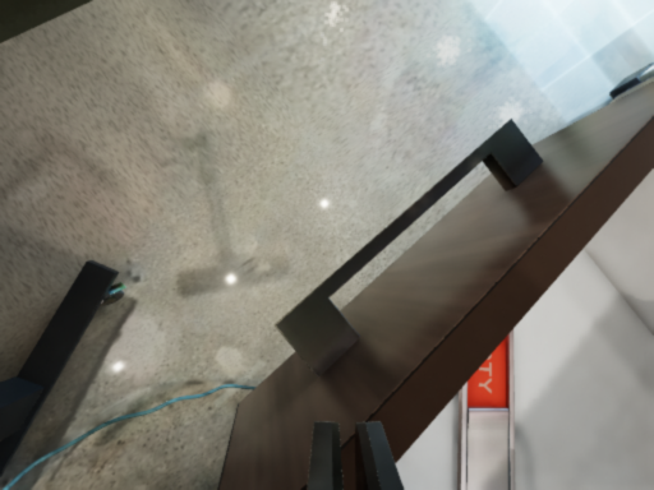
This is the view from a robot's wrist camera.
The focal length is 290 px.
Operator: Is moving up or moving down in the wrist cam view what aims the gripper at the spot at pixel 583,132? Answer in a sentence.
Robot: To point straight at the spot at pixel 583,132, the robot's hand shifts in its camera picture up.
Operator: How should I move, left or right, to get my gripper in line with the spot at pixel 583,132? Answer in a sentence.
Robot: From the hand's current position, the spot at pixel 583,132 is to the right.
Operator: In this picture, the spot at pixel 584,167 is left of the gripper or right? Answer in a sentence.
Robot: Relative to the gripper, the spot at pixel 584,167 is on the right.
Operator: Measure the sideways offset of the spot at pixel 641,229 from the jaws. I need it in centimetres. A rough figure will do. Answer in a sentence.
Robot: The side-to-side move that centers the gripper on the spot at pixel 641,229 is 24 cm right.
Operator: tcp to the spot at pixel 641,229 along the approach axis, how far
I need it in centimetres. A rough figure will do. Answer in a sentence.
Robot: In the gripper's forward direction, the gap from the tips to the spot at pixel 641,229 measures 14 cm.
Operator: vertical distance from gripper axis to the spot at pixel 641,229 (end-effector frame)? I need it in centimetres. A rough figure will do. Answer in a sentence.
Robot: The up/down move of the end effector in its own frame that lines it up with the spot at pixel 641,229 is 8 cm up.
